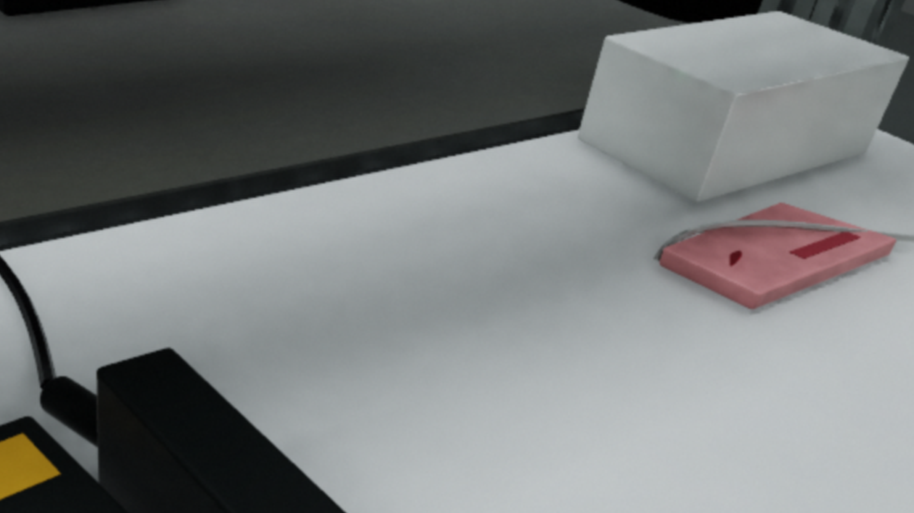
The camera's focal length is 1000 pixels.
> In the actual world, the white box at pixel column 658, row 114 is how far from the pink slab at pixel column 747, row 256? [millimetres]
111 millimetres
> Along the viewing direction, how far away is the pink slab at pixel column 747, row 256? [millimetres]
484 millimetres
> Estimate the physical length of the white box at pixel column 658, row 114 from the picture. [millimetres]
198 millimetres
